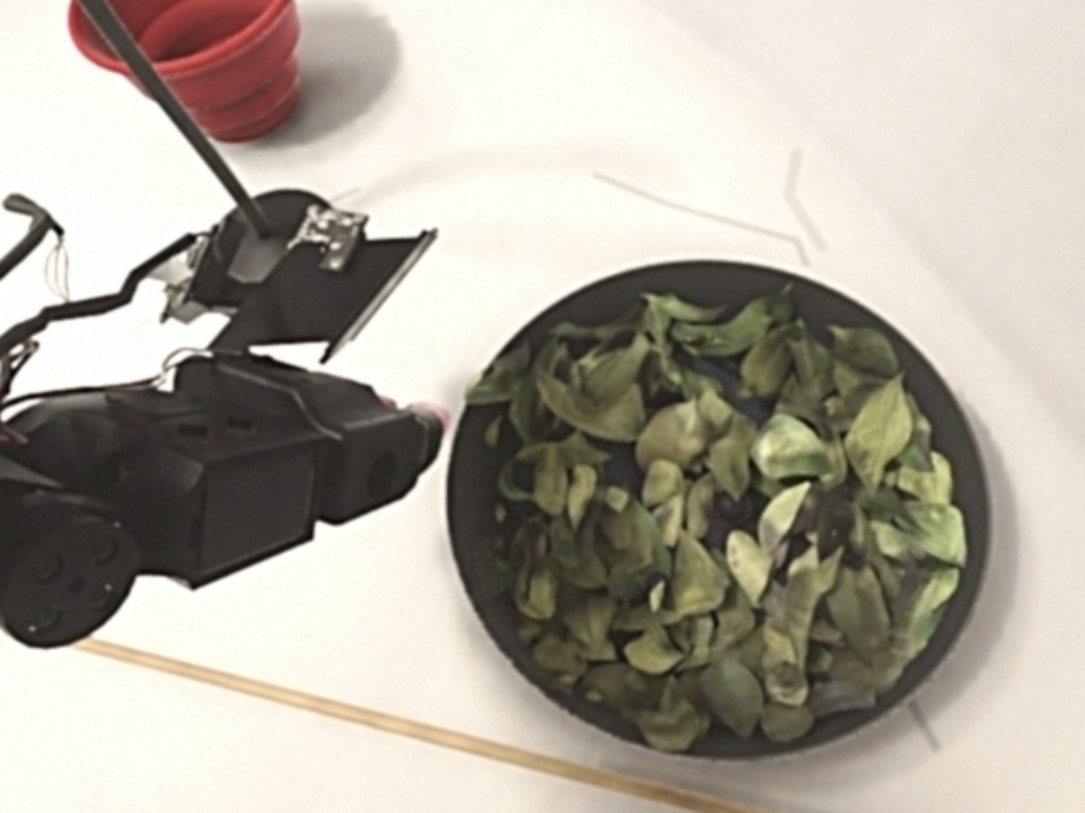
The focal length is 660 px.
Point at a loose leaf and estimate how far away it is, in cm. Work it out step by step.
Location: (728, 449)
Opposite edges: (724, 488), (736, 409)
Size in the image = √((736 − 724)² + (488 − 409)²) = 80 px
Actual size ≈ 3.7 cm
Depth = focal length × actual size ÷ size in the image = 660 × 3.7 ÷ 80 = 30.5 cm
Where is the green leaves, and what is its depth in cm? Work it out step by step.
Location: (887, 578)
Opposite edges: (876, 520), (879, 675)
Size in the image = √((879 − 876)² + (675 − 520)²) = 155 px
Actual size ≈ 6.5 cm
Depth = focal length × actual size ÷ size in the image = 660 × 6.5 ÷ 155 = 27.7 cm
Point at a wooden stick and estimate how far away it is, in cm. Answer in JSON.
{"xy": [720, 812], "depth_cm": 25.0}
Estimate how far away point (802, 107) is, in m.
0.366
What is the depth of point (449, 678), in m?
0.289
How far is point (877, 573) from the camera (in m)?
0.278
